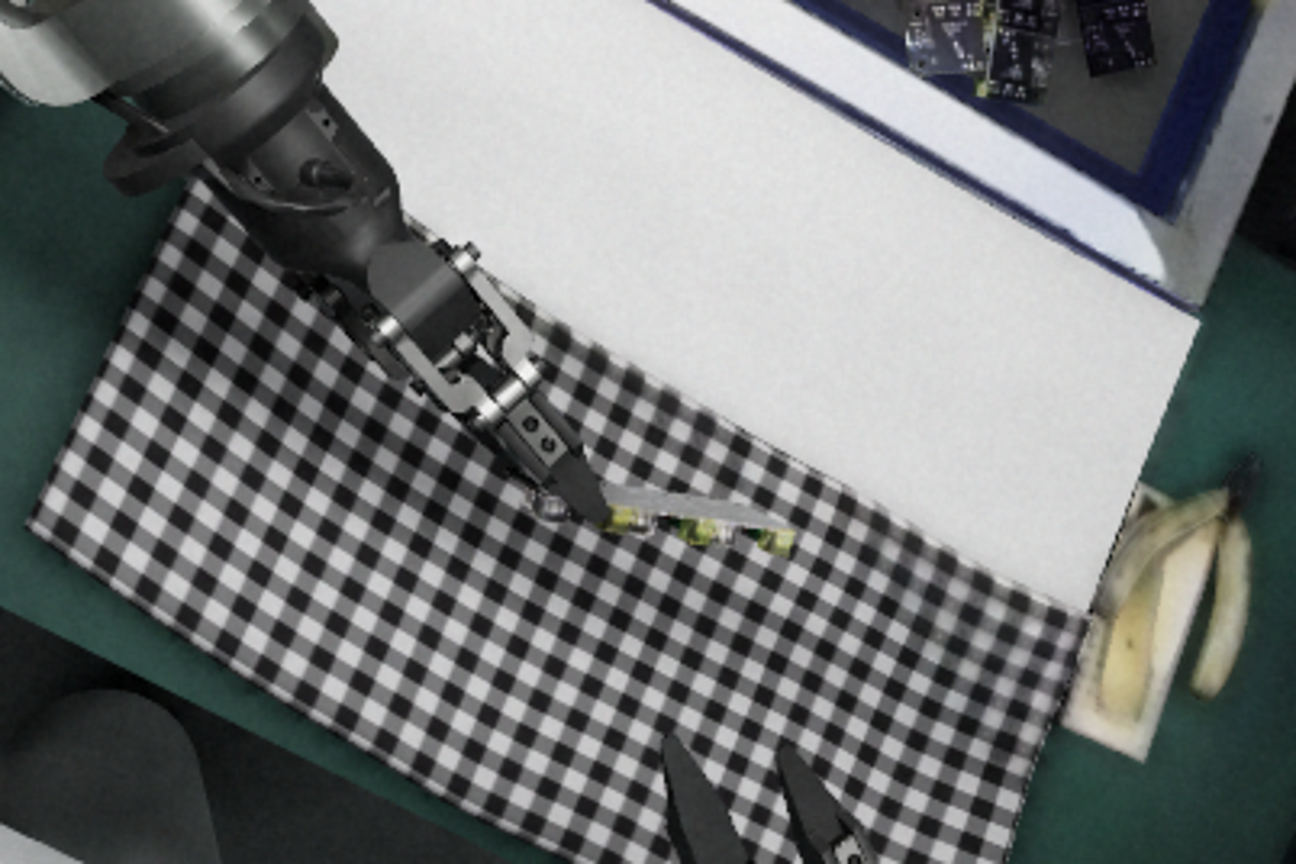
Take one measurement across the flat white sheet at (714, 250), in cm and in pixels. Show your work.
Physical size ≈ 15.3 cm
Endpoints: (644, 370), (805, 98)
Size in pixels = √((805 − 644)² + (370 − 98)²) = 316 px
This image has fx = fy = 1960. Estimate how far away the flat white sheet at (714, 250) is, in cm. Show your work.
Distance from the camera = focal length × physical size / size in pixels = 1960 × 15.3 / 316 = 94.9 cm
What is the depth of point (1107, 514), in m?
0.968
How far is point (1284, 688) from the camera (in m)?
1.000
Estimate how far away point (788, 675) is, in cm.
89.7
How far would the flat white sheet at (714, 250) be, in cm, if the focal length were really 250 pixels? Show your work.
Distance from the camera = focal length × physical size / size in pixels = 250 × 15.3 / 316 = 12.1 cm
